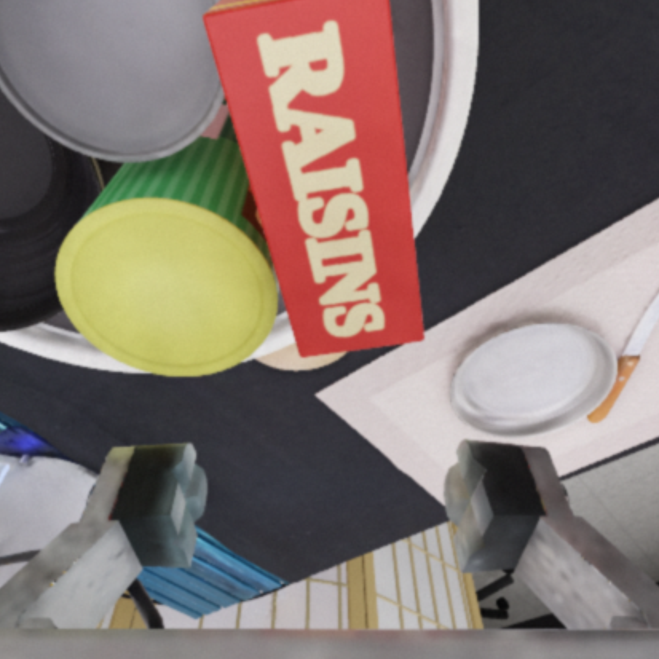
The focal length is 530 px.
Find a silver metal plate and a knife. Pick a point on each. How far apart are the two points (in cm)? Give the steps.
Silver metal plate: pixel (512, 404), depth ≈ 57.7 cm
Knife: pixel (631, 361), depth ≈ 52.7 cm
Gap in the image plane ≈ 11.4 cm
Depth gap = 57.7 - 52.7 = 5.0 cm
Distance = sqrt(gap in the image plane^2 + depth gap^2) = sqrt(11.4^2 + 5.0^2) = 12.4 cm
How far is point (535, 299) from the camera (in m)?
0.493
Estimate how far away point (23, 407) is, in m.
0.582
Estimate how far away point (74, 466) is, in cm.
62.7
